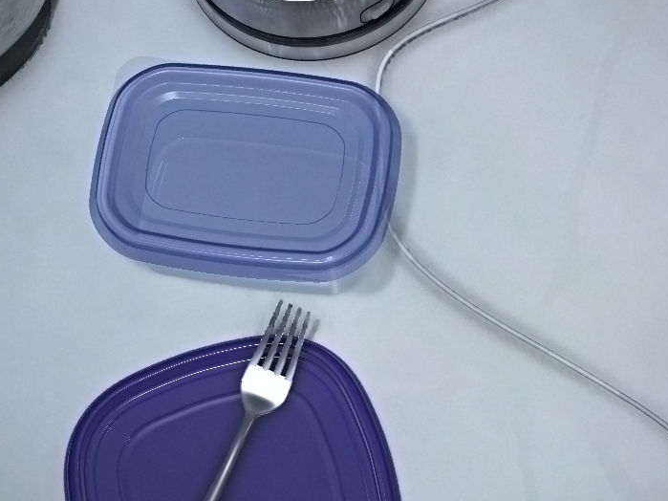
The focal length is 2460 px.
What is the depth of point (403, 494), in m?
1.312
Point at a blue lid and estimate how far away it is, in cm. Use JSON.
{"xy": [247, 191], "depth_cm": 132.2}
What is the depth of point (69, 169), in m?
1.409
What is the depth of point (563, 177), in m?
1.391
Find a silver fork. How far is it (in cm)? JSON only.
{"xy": [261, 396], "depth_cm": 133.5}
